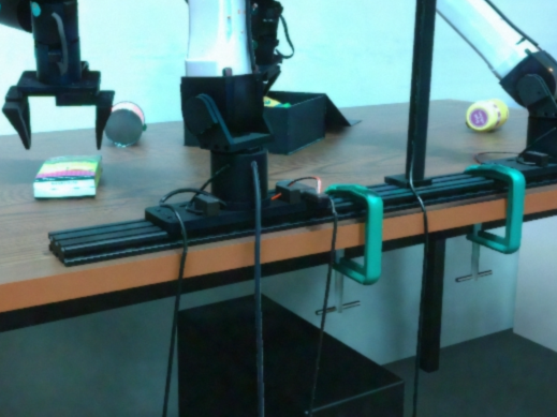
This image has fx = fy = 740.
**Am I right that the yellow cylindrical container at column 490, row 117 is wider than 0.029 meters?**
Yes

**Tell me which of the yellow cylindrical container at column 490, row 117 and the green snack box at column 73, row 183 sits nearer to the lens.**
The nearer one is the green snack box.

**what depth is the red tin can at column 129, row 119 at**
1.30 meters, roughly.

